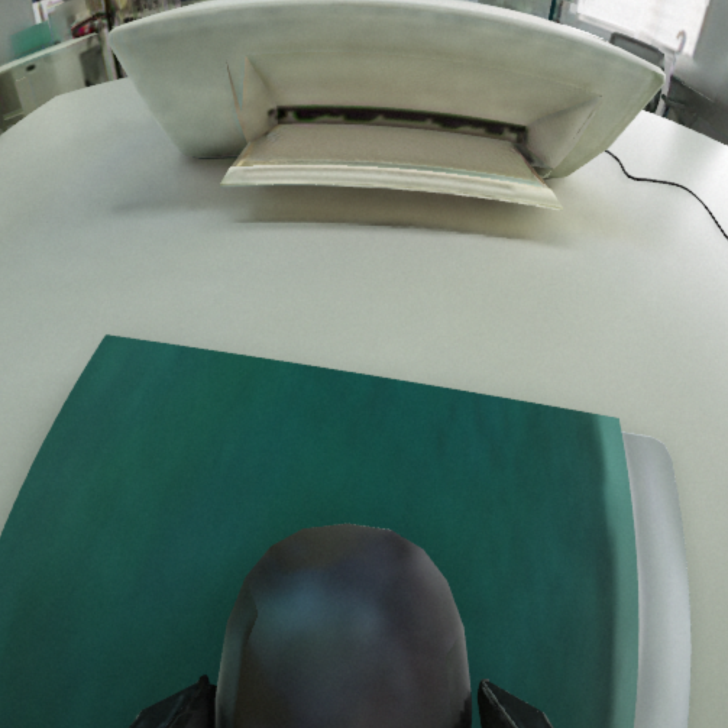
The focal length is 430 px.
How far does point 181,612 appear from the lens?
0.116 meters

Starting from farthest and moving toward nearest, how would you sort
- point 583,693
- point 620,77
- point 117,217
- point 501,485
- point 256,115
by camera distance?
point 256,115 > point 117,217 > point 620,77 > point 501,485 > point 583,693

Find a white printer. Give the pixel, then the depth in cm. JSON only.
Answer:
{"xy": [327, 55], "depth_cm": 24.6}

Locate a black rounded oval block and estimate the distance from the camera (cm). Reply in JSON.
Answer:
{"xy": [374, 650], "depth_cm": 7.5}

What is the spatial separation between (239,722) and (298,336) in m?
0.182

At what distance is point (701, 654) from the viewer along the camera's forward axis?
12.1cm

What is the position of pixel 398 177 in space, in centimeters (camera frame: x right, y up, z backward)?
(2.5, 13.1, -28.5)

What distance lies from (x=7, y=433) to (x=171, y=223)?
19.1cm

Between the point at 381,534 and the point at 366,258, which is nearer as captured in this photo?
the point at 381,534

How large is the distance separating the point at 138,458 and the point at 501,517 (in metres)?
0.140

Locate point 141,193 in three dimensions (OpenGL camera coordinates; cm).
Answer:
(-19.4, 15.4, -32.7)

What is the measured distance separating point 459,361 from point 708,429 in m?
0.163

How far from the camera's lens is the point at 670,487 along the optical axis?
0.526ft

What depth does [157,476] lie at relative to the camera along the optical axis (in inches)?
5.76

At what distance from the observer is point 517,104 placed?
1.019 ft

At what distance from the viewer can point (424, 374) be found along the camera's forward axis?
21.3 centimetres

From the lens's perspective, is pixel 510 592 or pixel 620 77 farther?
pixel 620 77

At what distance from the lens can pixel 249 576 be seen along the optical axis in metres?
0.099

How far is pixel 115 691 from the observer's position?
0.095 meters
